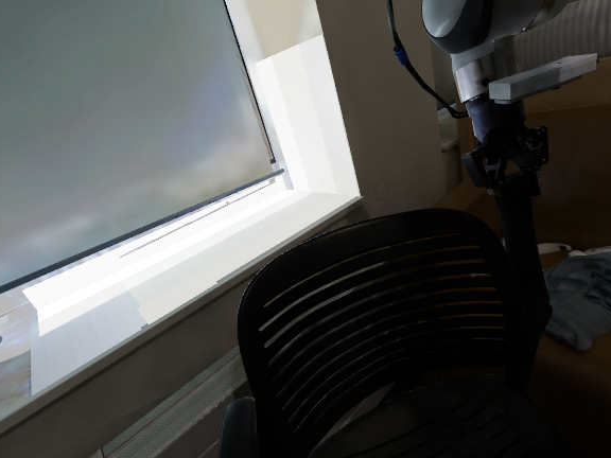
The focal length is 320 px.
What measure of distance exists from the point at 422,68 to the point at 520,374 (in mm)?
1042

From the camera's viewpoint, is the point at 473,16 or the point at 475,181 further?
the point at 475,181

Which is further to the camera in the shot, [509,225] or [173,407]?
[173,407]

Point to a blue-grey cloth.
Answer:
[599, 299]

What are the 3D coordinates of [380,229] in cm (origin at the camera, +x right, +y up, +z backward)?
(13.7, -0.1, -56.0)

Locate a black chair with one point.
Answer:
(528, 322)

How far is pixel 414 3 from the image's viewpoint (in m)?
1.06

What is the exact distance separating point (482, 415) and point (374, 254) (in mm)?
408

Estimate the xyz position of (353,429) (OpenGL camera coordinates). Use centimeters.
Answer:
(10.5, -41.9, -65.9)

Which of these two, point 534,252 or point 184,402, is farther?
point 184,402

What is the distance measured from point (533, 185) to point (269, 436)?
1.883ft

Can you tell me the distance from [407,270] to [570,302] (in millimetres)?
387

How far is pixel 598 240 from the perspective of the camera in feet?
2.96

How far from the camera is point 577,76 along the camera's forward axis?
38.7cm

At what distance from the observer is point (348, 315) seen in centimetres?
55.8

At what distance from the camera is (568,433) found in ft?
2.32

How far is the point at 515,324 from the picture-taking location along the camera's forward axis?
0.52 metres

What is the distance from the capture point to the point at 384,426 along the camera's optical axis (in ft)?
2.15

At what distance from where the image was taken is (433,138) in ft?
4.13
